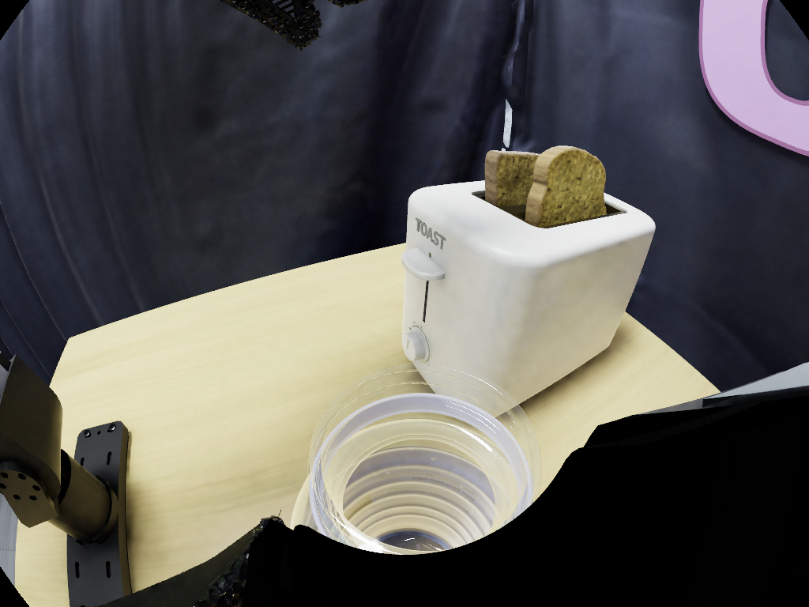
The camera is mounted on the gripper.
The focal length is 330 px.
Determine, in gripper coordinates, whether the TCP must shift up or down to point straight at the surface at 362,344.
down

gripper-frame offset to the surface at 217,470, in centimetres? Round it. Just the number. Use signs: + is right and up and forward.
[-16, -9, 12]

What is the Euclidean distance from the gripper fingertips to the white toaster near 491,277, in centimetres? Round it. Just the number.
14

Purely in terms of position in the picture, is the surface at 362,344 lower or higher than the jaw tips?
higher

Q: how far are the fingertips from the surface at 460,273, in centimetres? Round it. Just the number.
16

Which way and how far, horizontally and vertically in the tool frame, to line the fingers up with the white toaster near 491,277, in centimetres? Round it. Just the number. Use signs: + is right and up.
[5, 7]

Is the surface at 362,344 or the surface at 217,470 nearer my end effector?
surface at 217,470

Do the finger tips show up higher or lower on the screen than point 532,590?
higher

